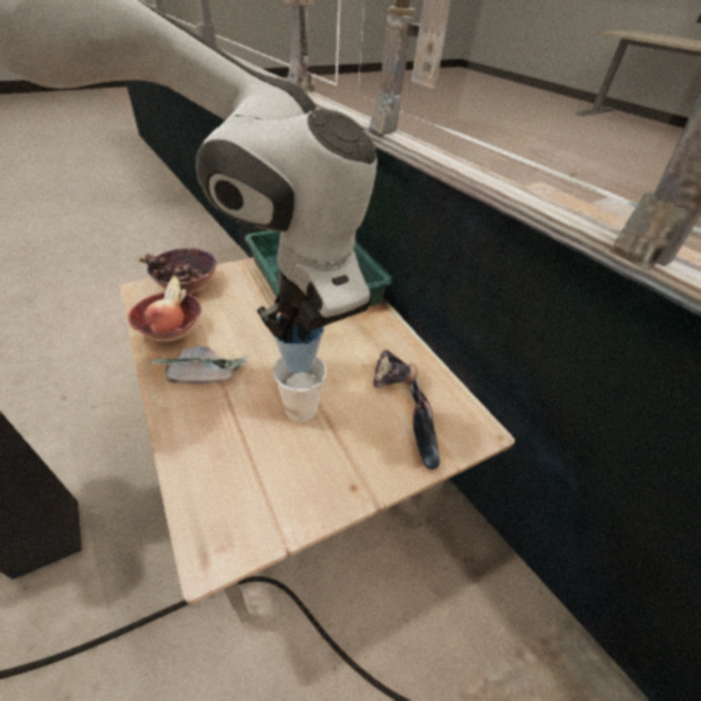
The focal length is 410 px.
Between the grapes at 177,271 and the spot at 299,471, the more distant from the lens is the grapes at 177,271.
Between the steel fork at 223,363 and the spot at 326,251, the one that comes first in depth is the spot at 326,251.
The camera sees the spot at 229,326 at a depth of 935 mm.
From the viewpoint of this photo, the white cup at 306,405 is 709 mm away.
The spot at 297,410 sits 717 mm from the camera.
